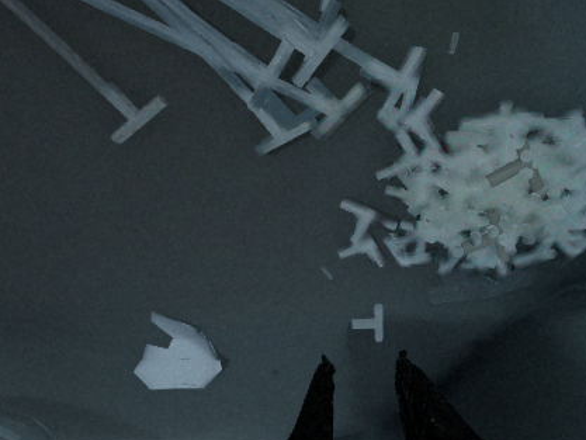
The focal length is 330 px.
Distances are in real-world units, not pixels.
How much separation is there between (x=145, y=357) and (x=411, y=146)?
136 millimetres

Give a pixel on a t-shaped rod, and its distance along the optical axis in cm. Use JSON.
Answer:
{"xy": [124, 108], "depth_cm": 9.1}

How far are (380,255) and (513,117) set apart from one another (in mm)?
55

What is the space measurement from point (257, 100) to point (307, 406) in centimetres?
7.8

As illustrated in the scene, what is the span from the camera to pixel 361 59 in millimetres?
80

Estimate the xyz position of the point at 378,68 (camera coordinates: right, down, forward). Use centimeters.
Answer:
(2.1, -3.8, 8.0)

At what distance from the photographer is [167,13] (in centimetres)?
7.5

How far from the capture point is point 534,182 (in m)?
0.081

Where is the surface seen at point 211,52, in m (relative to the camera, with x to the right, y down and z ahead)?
(-0.019, -0.039, 0.079)

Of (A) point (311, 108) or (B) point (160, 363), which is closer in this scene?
(A) point (311, 108)

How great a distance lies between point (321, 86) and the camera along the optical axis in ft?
0.277

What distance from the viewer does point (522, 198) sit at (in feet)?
0.273

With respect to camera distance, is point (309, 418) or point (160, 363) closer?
point (309, 418)

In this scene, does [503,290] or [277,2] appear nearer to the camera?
[277,2]

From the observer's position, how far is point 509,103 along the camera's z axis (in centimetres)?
7.6

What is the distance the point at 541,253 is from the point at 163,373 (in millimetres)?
153

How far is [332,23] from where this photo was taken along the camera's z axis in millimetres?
76

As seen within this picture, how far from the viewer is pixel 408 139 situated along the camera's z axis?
8.6 cm
